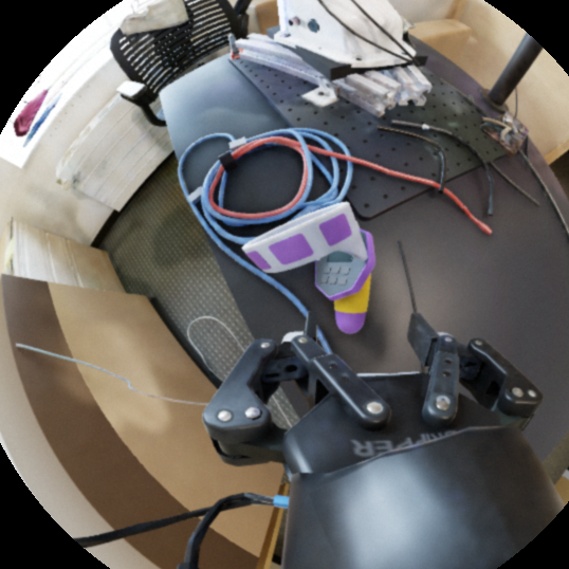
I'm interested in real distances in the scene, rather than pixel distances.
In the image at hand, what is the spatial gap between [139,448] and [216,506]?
1.599 feet

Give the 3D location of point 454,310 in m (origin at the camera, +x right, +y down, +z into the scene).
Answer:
(0.185, 0.028, 0.208)

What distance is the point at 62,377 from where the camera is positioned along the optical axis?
13.05 inches

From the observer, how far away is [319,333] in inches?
8.83

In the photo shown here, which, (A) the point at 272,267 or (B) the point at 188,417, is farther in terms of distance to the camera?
(B) the point at 188,417

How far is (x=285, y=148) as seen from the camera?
0.26 meters

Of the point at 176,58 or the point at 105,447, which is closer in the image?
the point at 105,447

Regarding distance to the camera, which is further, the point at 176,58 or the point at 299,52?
the point at 176,58

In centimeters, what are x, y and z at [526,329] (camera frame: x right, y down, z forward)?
(31.3, 5.8, 18.3)

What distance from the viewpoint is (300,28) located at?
188 millimetres

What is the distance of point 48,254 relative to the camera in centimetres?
64.7

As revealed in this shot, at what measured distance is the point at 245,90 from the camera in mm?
293

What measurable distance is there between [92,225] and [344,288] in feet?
4.86

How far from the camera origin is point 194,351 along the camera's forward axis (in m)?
0.94

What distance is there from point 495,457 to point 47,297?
32.09 inches

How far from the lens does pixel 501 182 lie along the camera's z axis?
209 millimetres

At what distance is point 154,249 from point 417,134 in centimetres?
117.9
